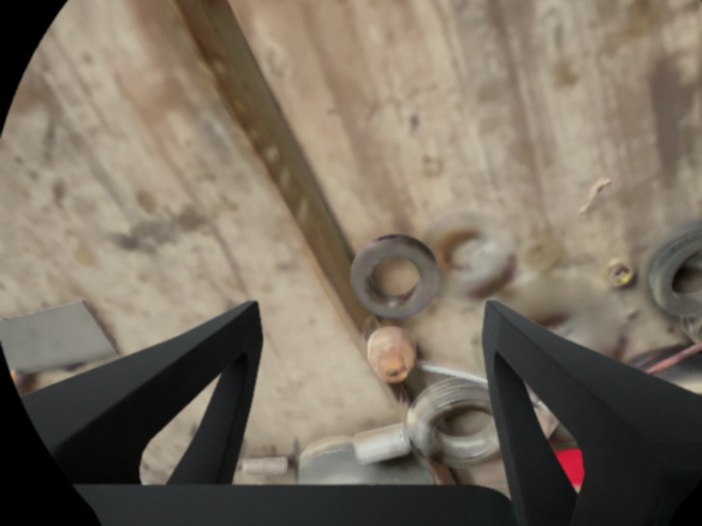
In the gripper's frame of reference, is point 652,369 up or down from the jaws' axis, and how much in inches?

Down: 1.4 inches.

Question for the scene: gripper goes 0.5 inches ahead in its facing direction — is the small washer near 358,274 still beyond it? Yes or no?

Yes.

How much do the fingers need to go left or right to get in line with the steel ruler in inches?

Left: 4.3 inches.

Distance from the jaw tips to the steel ruler along the approach axis in inches?

1.3 inches.

